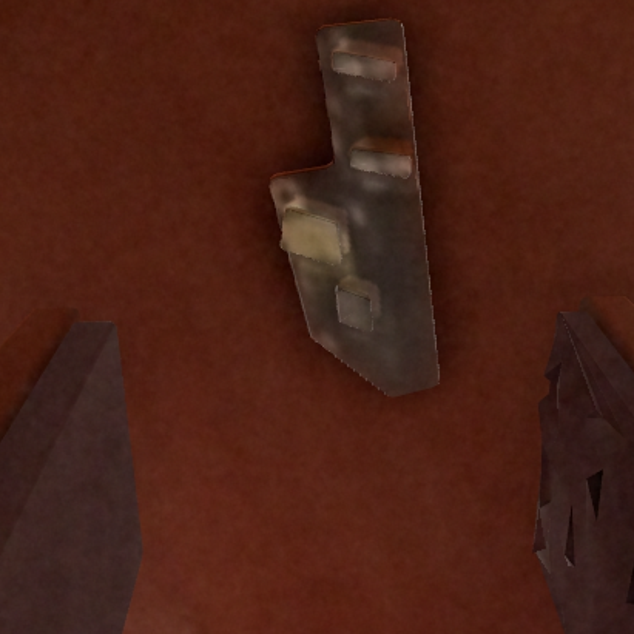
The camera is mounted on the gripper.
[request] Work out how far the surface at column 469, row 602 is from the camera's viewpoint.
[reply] roughly 13 centimetres
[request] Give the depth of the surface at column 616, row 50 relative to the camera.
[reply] roughly 11 centimetres
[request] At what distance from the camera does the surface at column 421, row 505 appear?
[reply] roughly 13 centimetres
